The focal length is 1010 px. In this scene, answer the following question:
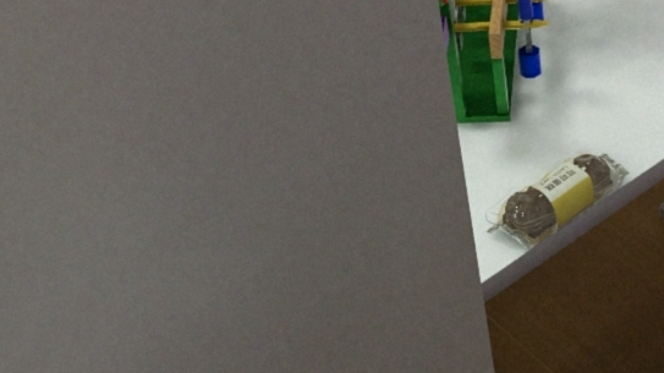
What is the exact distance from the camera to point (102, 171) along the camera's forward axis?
55.2 cm

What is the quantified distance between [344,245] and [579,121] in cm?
34.8

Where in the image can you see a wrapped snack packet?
(603,175)

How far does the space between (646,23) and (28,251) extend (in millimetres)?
709

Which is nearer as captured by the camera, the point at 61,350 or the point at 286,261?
the point at 61,350

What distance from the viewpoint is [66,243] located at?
0.563 meters

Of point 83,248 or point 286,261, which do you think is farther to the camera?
point 286,261

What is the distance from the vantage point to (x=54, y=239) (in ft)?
1.826

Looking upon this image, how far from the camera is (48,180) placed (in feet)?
1.762

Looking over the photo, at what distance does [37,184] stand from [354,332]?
0.924 ft

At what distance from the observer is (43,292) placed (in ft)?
1.869

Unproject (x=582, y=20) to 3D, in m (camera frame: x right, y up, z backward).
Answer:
(0.266, 0.177, -1.052)

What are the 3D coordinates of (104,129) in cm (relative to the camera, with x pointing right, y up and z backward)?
(-11.8, 3.0, -54.0)

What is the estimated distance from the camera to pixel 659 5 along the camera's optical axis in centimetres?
104.5

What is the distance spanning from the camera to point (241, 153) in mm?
598

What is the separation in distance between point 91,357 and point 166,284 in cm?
6.0

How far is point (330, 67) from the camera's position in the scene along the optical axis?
1.981 feet

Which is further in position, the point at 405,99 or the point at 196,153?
the point at 405,99
